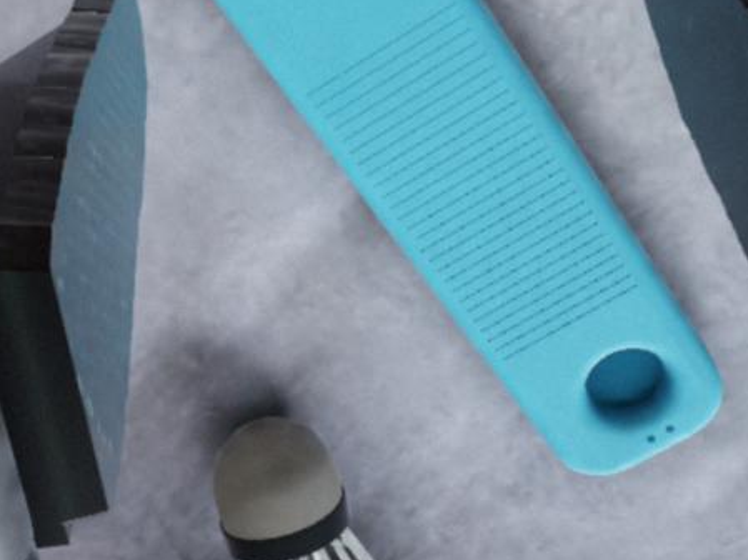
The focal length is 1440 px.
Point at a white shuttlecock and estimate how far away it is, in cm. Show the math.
Position in the image: (279, 497)
Endpoints: (222, 531), (339, 483)
Size in the image = sqrt((339 - 222)**2 + (531 - 483)**2) = 126 px
True size ~ 2.4 cm
Distance from the camera = focal length * true size / size in the image = 1440 * 2.4 / 126 = 27.4 cm
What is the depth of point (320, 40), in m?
0.230
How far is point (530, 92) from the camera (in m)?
0.238
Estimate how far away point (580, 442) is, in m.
0.273
